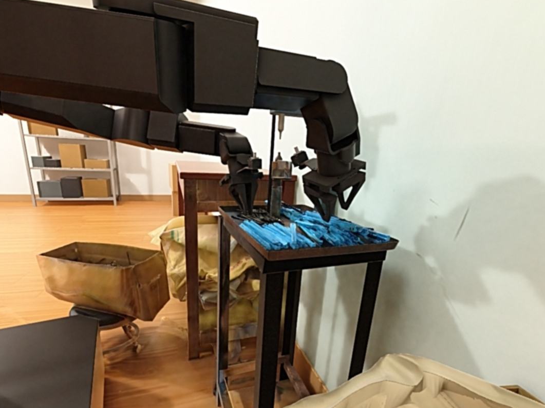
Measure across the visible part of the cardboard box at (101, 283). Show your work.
True span ≈ 27.0 cm
Edge pixels: (98, 308), (108, 243)
Apparent span = sqrt((108 - 98)^2 + (308 - 243)^2) = 66 px
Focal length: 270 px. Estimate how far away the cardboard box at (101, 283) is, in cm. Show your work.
Distance = focal length * true span / apparent span = 270 * 27.0 / 66 = 110.5 cm
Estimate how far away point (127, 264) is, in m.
1.180
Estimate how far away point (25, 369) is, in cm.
72.0
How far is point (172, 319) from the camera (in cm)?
138.3
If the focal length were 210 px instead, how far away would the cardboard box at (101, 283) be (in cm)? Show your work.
Distance = focal length * true span / apparent span = 210 * 27.0 / 66 = 85.9 cm
